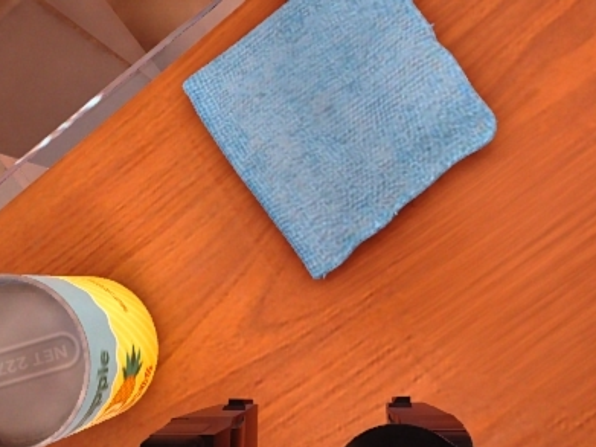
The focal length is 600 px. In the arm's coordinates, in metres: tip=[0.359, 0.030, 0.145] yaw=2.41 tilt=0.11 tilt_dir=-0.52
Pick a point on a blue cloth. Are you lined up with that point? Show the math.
Blue cloth: at (299, 99)
Where the gripper would land: (355, 391)
Error right in the image ≈ -0.022 m
Error up in the image ≈ 0.125 m
Image right, in the arm's axes = (cos(yaw), sin(yaw)) = (cos(2.41), sin(2.41)) = (-0.744, 0.668)
Image up, in the arm's axes = (-sin(yaw), cos(yaw)) = (-0.668, -0.744)
Move = error right × image right + error up × image up = -0.022 × (-0.744, 0.668) + 0.125 × (-0.668, -0.744) = (-0.067, -0.108) m
New position = tip + move = (0.359, 0.030) + (-0.067, -0.108) = (0.292, -0.078) m
Distance to move = √((-0.067)² + (-0.108)²) = 0.127 m
Lined up (within 0.02 m)? 0.127 ≥ 0.02, so no
